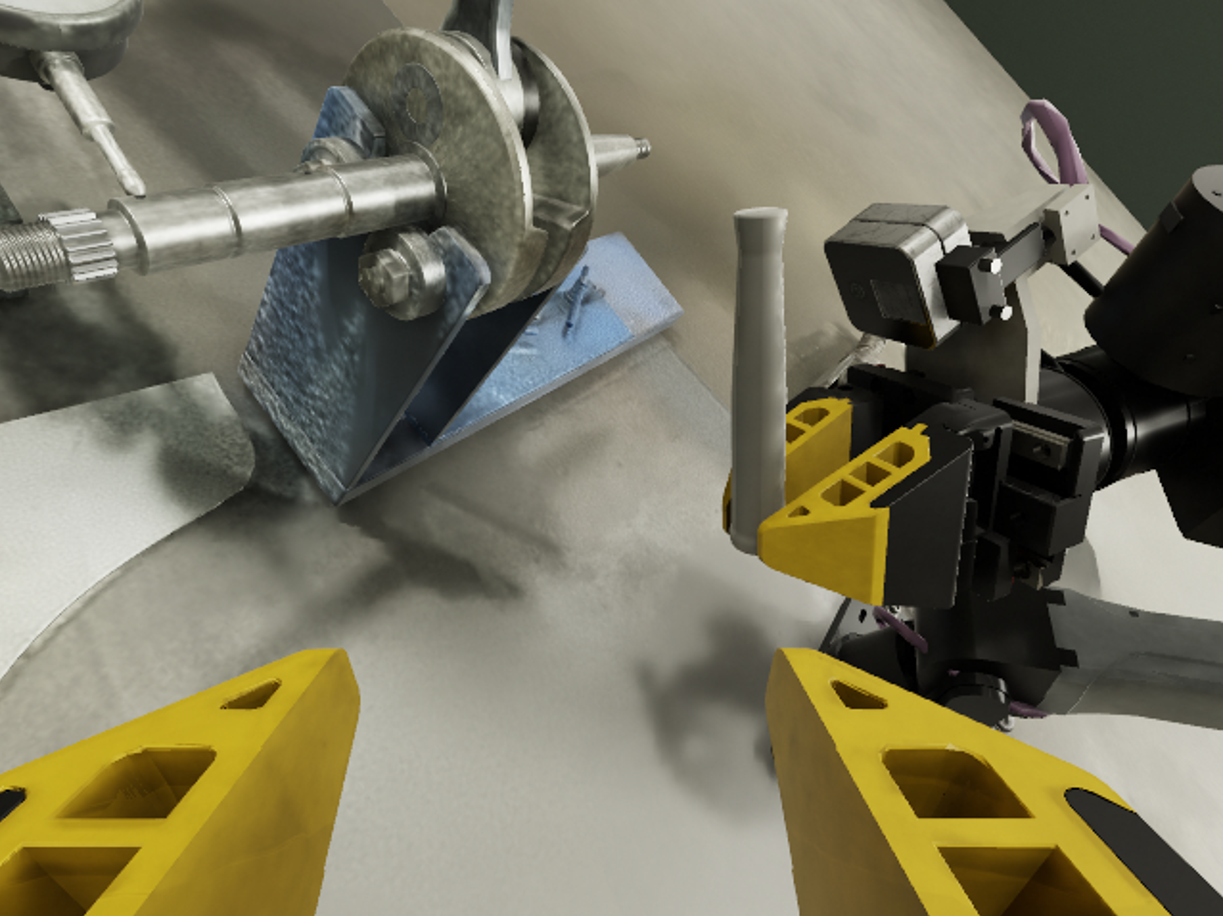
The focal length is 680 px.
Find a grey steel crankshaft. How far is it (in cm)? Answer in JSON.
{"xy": [470, 165], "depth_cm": 21.6}
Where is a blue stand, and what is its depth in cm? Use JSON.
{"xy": [351, 363], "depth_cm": 29.2}
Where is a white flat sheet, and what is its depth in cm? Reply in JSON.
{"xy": [54, 480], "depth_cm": 30.0}
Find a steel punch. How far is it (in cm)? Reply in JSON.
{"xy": [756, 263], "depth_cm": 19.1}
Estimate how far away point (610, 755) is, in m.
0.382
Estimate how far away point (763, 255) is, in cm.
19.0
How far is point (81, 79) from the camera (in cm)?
17.7
